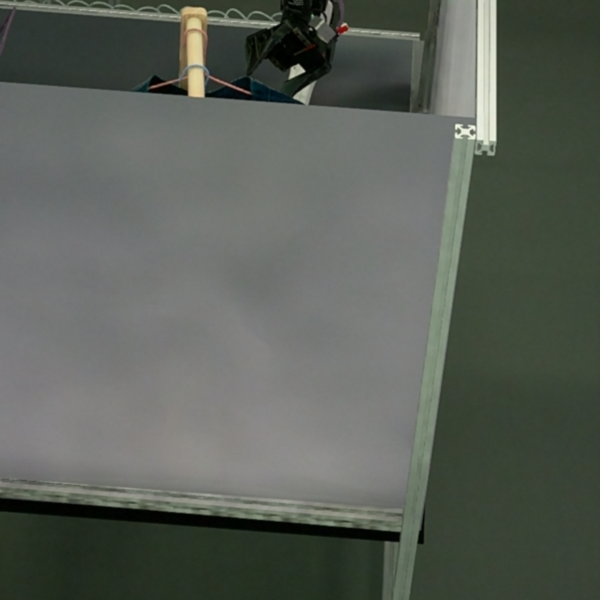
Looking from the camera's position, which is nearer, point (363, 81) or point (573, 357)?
point (363, 81)

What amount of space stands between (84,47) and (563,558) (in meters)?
1.516

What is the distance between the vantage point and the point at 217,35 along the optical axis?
5.086 m

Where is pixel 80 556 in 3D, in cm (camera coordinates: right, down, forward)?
(-47.2, 55.3, 507.8)

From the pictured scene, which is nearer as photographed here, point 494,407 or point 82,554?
point 82,554

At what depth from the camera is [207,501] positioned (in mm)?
4227

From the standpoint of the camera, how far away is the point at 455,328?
5600 mm

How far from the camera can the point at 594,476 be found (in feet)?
17.419

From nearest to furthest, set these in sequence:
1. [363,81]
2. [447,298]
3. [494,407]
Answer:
[447,298] < [363,81] < [494,407]

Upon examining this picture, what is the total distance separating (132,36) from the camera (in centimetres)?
507.0

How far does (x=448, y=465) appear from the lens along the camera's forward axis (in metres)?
5.309

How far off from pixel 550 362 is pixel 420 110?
0.868m

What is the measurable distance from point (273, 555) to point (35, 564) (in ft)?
1.678

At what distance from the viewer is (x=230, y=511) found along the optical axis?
4.240m

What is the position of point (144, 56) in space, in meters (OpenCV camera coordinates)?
(-0.331, -0.519, 5.026)

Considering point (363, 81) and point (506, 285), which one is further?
point (506, 285)

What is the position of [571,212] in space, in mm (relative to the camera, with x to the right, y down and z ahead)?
(678, -218, 5893)

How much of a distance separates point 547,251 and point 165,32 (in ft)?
4.046

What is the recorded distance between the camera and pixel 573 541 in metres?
5.179

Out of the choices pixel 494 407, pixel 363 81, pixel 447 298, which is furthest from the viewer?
pixel 494 407

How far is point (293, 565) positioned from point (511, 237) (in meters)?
1.159

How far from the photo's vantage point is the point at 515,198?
5917mm

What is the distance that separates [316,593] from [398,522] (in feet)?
2.851
